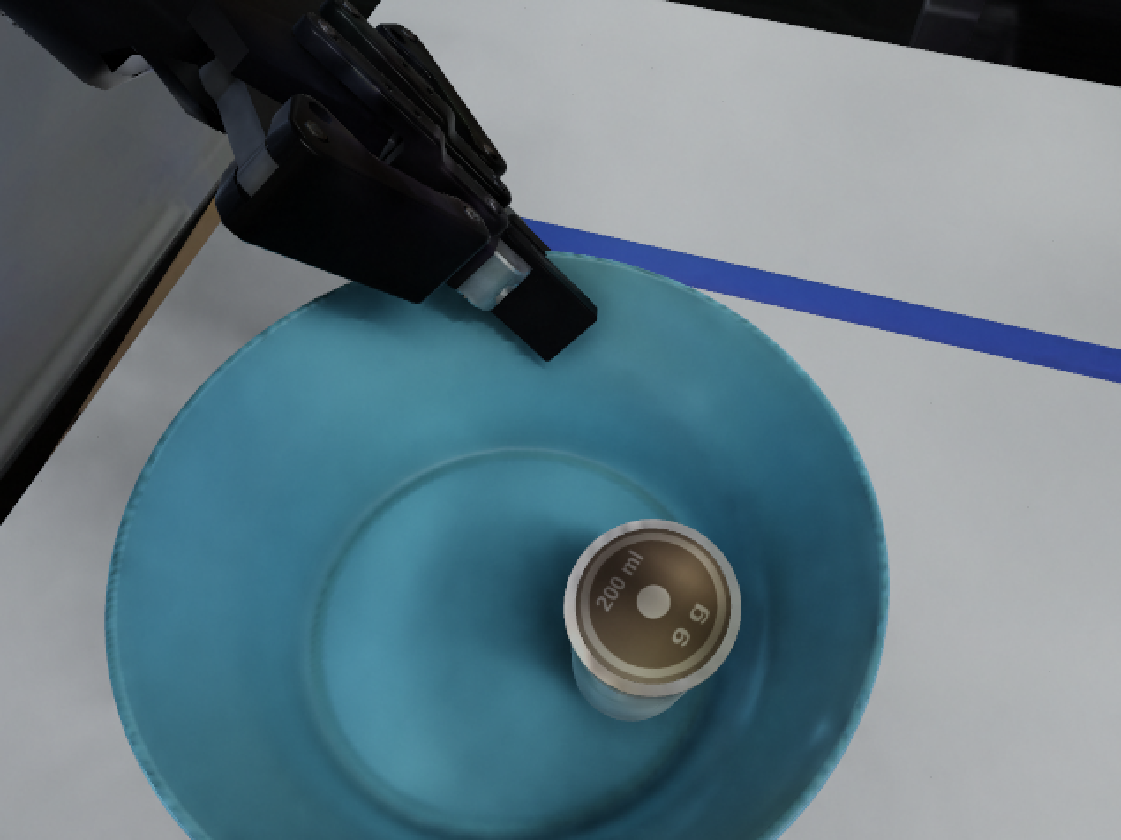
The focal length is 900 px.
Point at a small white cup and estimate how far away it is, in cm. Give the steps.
Pixel: (680, 607)
Edge pixels: (638, 520), (669, 707)
Apparent size = √((669 - 638)² + (707 - 520)²) = 190 px
Real size ≈ 4.8 cm
Distance from the camera = focal length × real size / apparent size = 900 × 4.8 / 190 = 22.7 cm
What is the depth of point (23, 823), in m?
0.330
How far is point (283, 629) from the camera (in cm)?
24.9
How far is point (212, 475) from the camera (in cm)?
22.9
